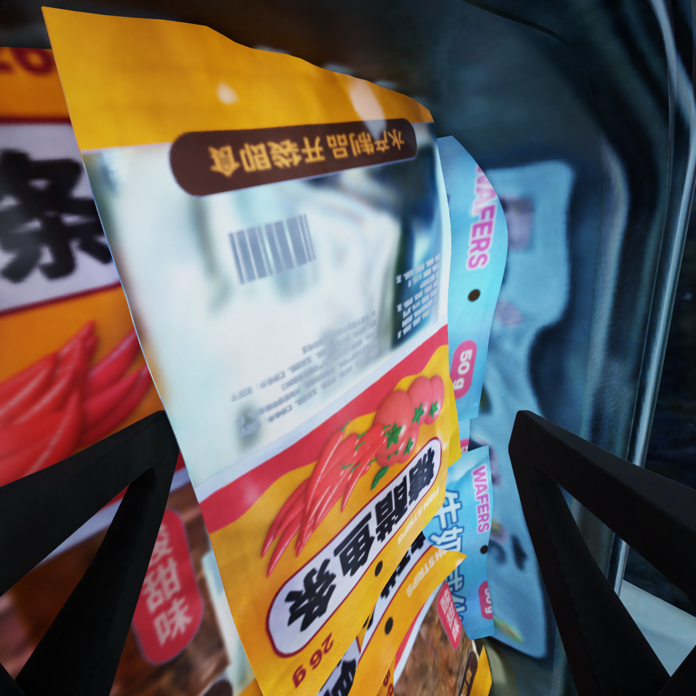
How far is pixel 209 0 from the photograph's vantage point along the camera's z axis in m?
0.08

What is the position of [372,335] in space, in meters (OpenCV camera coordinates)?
(0.009, -0.004, 0.156)

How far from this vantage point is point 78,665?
0.08m

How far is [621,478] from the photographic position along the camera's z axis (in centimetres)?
7.5

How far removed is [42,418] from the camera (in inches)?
3.92

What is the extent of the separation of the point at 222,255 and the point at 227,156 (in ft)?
0.08

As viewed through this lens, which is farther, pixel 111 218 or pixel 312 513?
pixel 312 513

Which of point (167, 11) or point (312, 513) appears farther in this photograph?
point (312, 513)

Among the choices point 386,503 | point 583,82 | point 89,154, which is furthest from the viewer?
point 386,503

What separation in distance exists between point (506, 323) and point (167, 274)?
172 mm

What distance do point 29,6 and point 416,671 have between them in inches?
12.27

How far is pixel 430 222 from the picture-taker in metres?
0.17

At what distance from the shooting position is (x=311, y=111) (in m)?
0.12

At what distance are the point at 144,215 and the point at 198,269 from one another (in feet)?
0.05

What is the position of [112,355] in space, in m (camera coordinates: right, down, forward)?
(-0.057, 0.002, 0.108)

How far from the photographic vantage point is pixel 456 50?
0.13m

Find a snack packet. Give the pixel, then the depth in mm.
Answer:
(249, 270), 114 mm

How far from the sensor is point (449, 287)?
0.21 metres
